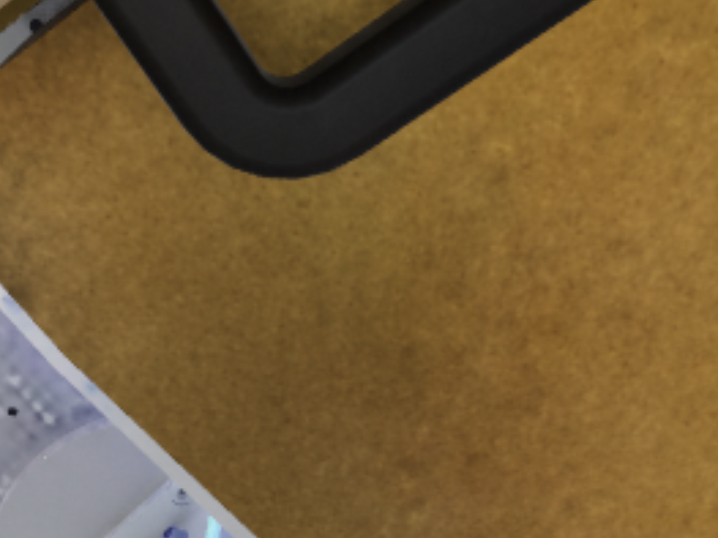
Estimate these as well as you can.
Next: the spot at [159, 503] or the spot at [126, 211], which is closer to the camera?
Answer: the spot at [126, 211]
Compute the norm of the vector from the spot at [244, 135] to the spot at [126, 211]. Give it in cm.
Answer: 17.8 cm
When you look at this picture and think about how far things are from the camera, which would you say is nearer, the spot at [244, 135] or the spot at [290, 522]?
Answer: the spot at [244, 135]
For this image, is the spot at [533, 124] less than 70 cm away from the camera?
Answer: yes
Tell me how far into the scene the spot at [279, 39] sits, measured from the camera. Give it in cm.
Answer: 38.7 cm
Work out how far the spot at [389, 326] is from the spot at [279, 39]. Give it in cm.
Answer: 13.9 cm
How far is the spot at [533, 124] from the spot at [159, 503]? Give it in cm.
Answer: 40.8 cm
